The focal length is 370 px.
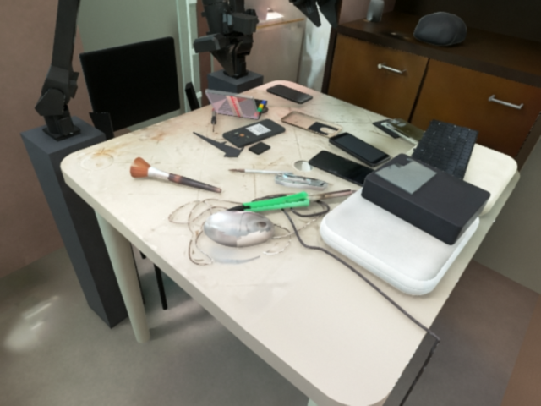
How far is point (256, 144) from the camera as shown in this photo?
913 millimetres

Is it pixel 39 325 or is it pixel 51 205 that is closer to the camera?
pixel 51 205

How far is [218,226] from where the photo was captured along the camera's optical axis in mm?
633

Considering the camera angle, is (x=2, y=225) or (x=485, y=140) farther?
(x=2, y=225)

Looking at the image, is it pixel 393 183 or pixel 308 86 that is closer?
pixel 393 183

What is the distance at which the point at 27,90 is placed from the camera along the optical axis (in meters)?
1.185

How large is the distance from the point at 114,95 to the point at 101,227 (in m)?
0.452

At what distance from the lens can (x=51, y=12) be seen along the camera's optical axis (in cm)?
113.8

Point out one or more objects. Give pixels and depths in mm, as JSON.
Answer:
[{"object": "dark grey box", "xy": [445, 207], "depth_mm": 623}, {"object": "brown soft brush", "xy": [143, 170], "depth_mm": 760}, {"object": "silver folding knife", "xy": [311, 182], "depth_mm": 791}, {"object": "grey cylinder", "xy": [378, 9], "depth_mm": 1193}, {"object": "white slab", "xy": [390, 251], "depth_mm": 596}, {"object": "black phone", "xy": [340, 167], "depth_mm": 852}]

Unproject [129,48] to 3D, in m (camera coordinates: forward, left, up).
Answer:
(1.094, 0.418, 0.458)

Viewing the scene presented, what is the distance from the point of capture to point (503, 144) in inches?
39.56

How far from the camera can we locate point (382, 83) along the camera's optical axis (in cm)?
115.5

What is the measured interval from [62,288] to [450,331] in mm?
1447

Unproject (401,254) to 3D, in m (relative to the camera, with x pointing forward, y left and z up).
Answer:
(0.593, -0.210, -0.082)

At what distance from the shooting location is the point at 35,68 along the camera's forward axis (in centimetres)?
117.2

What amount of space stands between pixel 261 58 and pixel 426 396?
139.2 cm

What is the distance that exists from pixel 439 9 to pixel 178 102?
3.218ft

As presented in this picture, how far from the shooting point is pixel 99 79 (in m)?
1.066
